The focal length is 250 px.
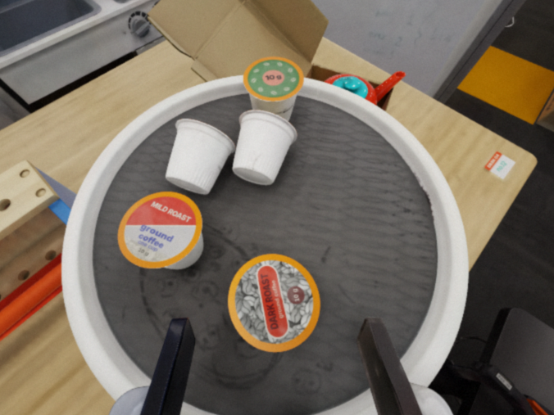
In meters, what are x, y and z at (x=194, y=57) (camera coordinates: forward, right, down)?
(0.330, -0.114, -0.203)

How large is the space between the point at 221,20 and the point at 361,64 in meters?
0.330

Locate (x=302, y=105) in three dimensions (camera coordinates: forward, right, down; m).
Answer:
(0.252, 0.024, -0.103)

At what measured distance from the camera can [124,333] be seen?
0.159m

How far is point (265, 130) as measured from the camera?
0.184 meters

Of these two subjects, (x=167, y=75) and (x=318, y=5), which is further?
(x=318, y=5)

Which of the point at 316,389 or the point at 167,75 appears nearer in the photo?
the point at 316,389

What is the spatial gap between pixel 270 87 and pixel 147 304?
19.0 cm

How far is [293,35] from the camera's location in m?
0.420

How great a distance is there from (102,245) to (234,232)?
0.101 metres

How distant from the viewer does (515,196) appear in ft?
1.411

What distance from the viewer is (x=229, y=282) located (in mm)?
179

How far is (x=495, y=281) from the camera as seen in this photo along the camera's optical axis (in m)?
1.194

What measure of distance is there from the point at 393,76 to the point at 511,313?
17.28 inches

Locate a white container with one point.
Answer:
[283, 321]

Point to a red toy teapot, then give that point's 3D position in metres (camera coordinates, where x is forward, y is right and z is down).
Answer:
(374, 98), at (0.396, 0.151, -0.170)

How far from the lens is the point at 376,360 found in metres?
0.100

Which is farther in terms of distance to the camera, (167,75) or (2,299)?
(167,75)

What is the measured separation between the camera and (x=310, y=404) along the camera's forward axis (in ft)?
0.491
